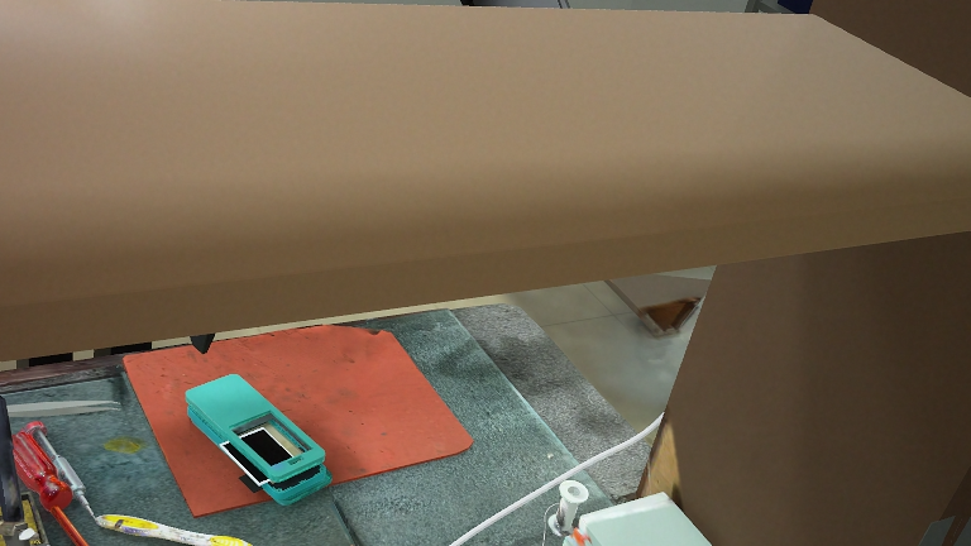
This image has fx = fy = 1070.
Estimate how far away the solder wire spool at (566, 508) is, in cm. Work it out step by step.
True size ≈ 4.6 cm
Edges: (556, 534), (577, 482)
Size in the image = √((577 - 556)² + (534 - 482)²) = 56 px
Distance = focal length · true size / size in the image = 1070 · 4.6 / 56 = 87.9 cm
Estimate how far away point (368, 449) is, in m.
0.889
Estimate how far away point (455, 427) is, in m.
0.935
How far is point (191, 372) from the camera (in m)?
0.927
